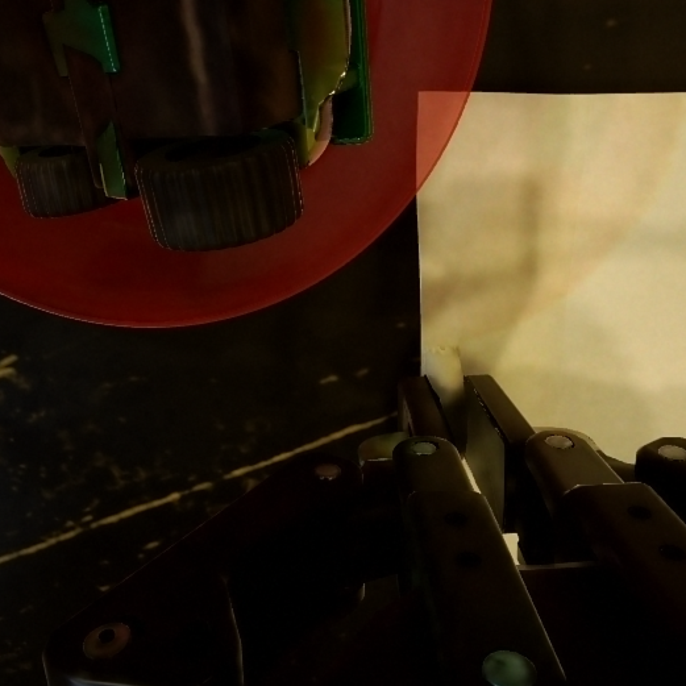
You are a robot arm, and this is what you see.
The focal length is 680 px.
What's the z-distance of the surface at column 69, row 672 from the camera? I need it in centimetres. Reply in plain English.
Measured from the camera, the surface at column 69, row 672 is 7.6 cm away.

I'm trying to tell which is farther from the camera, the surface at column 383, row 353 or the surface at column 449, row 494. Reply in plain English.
Of the surface at column 383, row 353 and the surface at column 449, row 494, the one with the larger depth is the surface at column 383, row 353.

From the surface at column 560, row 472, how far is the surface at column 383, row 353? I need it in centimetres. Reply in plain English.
The real-world distance between the surface at column 560, row 472 and the surface at column 383, row 353 is approximately 7.8 cm.

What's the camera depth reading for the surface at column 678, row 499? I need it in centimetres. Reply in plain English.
The distance between the lens and the surface at column 678, row 499 is 11.6 cm.

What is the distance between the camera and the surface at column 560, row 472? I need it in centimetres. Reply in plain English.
The surface at column 560, row 472 sits 11.4 cm from the camera.

